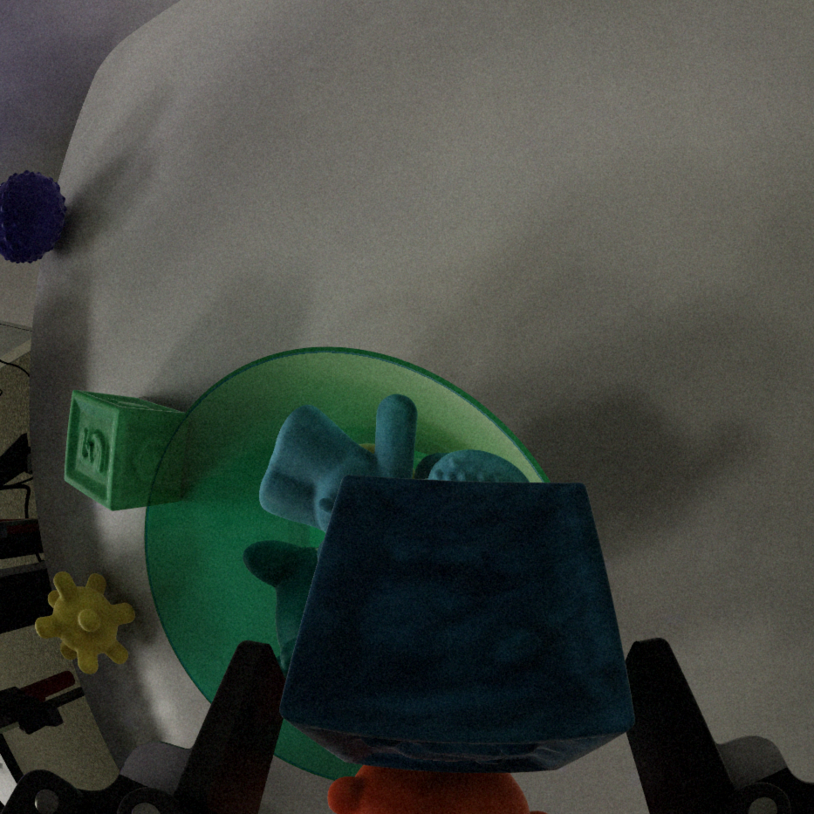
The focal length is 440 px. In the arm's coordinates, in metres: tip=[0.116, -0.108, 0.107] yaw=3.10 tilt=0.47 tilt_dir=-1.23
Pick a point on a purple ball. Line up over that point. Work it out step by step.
Purple ball: at (20, 197)
Going straight down, the gripper lands at: (475, 592)
Error right in the image ≈ -0.370 m
Error up in the image ≈ 0.223 m
Image right, in the arm's axes = (cos(yaw), sin(yaw)) = (cos(3.10), sin(3.10)) = (-0.999, 0.042)
Image up, in the arm's axes = (-sin(yaw), cos(yaw)) = (-0.042, -0.999)
Move = error right × image right + error up × image up = -0.370 × (-0.999, 0.042) + 0.223 × (-0.042, -0.999) = (0.360, -0.238) m
Goal = tip + move = (0.116, -0.108) + (0.360, -0.238) = (0.476, -0.346) m
Distance to move = √(0.360² + (-0.238)²) = 0.432 m
Lined up before the move (within 0.02 m)? 0.432 ≥ 0.02, so no
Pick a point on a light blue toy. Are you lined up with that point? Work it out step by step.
Light blue toy: at (300, 449)
Going straight down, the gripper lands at: (475, 592)
Error right in the image ≈ -0.058 m
Error up in the image ≈ 0.042 m
Image right, in the arm's axes = (cos(yaw), sin(yaw)) = (cos(3.10), sin(3.10)) = (-0.999, 0.042)
Image up, in the arm's axes = (-sin(yaw), cos(yaw)) = (-0.042, -0.999)
Move = error right × image right + error up × image up = -0.058 × (-0.999, 0.042) + 0.042 × (-0.042, -0.999) = (0.056, -0.044) m
Goal = tip + move = (0.116, -0.108) + (0.056, -0.044) = (0.172, -0.152) m
Distance to move = √(0.056² + (-0.044)²) = 0.071 m
Lined up (within 0.02 m)? 0.071 ≥ 0.02, so no
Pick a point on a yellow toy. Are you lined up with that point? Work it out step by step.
Yellow toy: at (88, 610)
Going straight down, the gripper lands at: (475, 592)
Error right in the image ≈ -0.241 m
Error up in the image ≈ -0.074 m
Image right, in the arm's axes = (cos(yaw), sin(yaw)) = (cos(3.10), sin(3.10)) = (-0.999, 0.042)
Image up, in the arm's axes = (-sin(yaw), cos(yaw)) = (-0.042, -0.999)
Move = error right × image right + error up × image up = -0.241 × (-0.999, 0.042) + (-0.074) × (-0.042, -0.999) = (0.244, 0.064) m
Goal = tip + move = (0.116, -0.108) + (0.244, 0.064) = (0.360, -0.044) m
Distance to move = √(0.244² + 0.064²) = 0.252 m
Lined up (within 0.02 m)? 0.252 ≥ 0.02, so no
